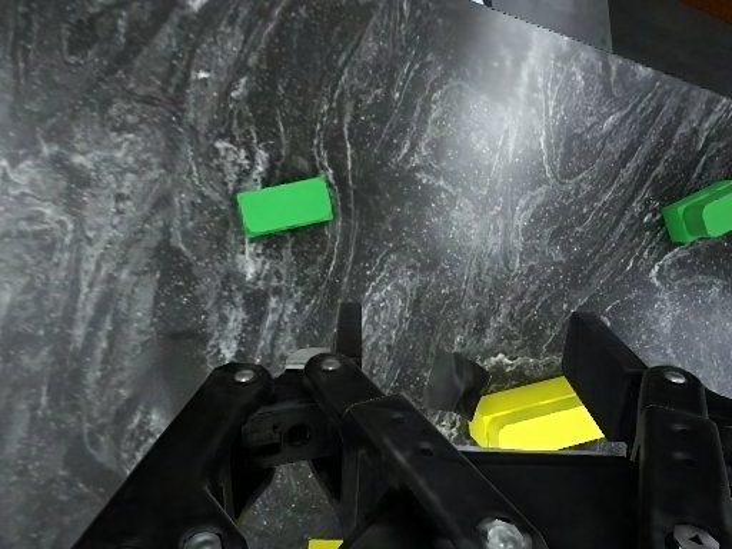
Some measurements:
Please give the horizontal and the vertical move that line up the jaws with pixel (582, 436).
About 12.8 centimeters to the right and 17.1 centimeters down.
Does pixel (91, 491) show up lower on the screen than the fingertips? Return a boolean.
True.
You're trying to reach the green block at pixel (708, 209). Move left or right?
Right, that's it.
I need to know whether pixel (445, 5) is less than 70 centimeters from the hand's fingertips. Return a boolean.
True
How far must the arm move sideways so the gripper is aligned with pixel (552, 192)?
Maybe 12.0 centimeters to the right.
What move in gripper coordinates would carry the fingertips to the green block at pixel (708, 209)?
The TCP reaches the green block at pixel (708, 209) after a tool-frame translation of 23.8 centimeters to the right, 1.7 centimeters down and 24.9 centimeters forward.
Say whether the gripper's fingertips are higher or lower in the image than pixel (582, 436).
The gripper's fingertips are higher in the image.
